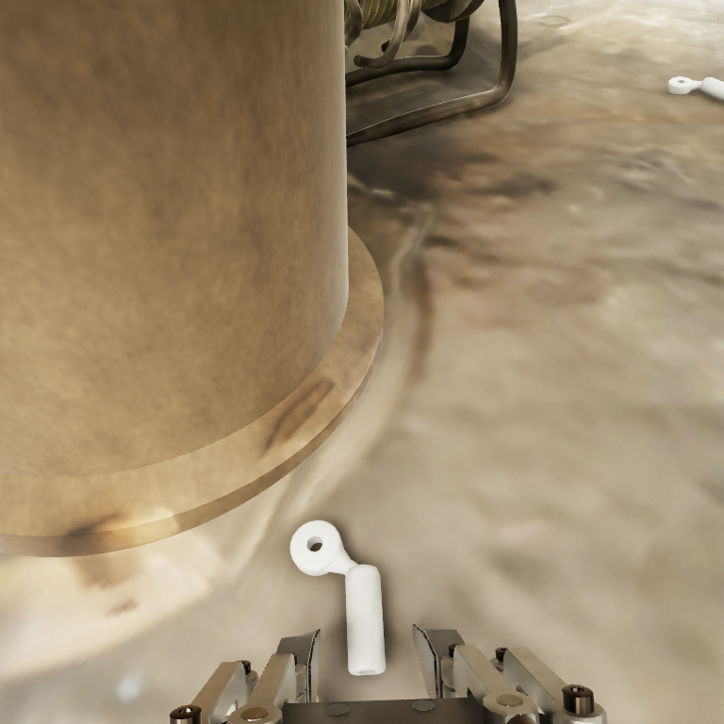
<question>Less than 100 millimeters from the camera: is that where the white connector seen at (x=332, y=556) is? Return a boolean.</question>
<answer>false</answer>
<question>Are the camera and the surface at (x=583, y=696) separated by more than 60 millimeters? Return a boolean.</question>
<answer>true</answer>
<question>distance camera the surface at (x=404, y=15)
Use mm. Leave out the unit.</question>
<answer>425</answer>
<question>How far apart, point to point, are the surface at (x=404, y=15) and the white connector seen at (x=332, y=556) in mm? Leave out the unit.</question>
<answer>416</answer>
